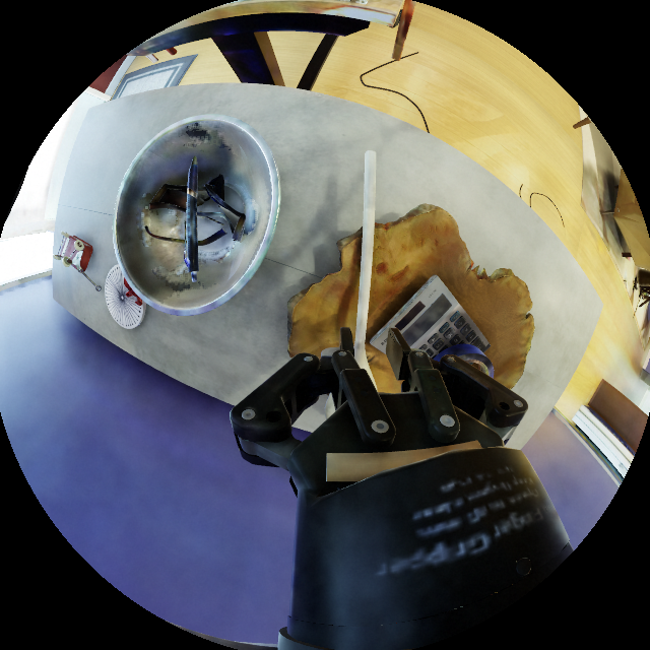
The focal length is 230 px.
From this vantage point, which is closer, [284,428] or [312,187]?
[284,428]

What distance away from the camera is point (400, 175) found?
213 millimetres

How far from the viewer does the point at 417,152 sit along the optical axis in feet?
0.66

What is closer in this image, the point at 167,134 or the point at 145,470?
the point at 167,134

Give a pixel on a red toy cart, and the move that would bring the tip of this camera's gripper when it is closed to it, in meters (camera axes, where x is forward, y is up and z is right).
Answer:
(72, 257), offset (0.044, 0.129, -0.467)

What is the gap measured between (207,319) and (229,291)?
0.383 ft

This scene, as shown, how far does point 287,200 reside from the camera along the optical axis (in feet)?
0.74

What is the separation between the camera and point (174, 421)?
0.849ft

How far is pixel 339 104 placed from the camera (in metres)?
0.18

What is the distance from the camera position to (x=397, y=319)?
224 millimetres

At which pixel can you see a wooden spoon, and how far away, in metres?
(370,167), 0.155 metres

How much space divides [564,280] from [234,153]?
1.684 feet

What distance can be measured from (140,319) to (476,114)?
1591 millimetres

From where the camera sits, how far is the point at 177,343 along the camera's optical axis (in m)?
0.29

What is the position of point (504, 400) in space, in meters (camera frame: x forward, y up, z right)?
(0.080, -0.035, 0.082)

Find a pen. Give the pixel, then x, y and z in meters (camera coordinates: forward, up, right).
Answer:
[192, 210], at (0.182, 0.112, -0.130)

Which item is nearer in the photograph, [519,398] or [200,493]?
[519,398]

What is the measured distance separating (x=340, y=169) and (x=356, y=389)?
23.3 cm

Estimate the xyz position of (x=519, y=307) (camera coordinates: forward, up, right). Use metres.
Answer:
(0.210, 0.021, 0.234)

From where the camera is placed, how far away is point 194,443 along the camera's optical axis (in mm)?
245
